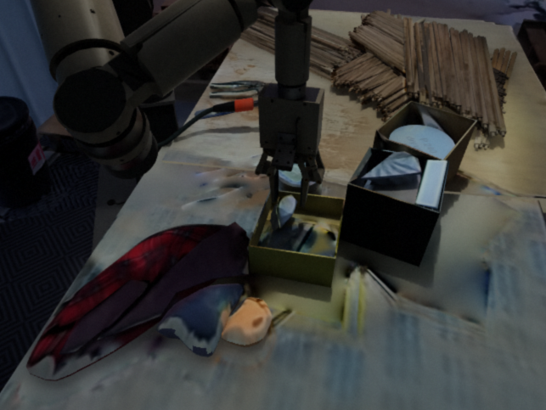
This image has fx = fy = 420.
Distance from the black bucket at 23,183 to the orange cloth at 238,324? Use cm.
161.9 centimetres

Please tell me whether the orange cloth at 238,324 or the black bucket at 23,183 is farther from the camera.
The black bucket

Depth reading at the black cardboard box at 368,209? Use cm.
64.9 centimetres

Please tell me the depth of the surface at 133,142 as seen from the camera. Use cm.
47.7 centimetres

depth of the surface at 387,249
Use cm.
68.4 centimetres

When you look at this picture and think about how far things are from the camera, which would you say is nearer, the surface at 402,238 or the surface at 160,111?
The surface at 402,238

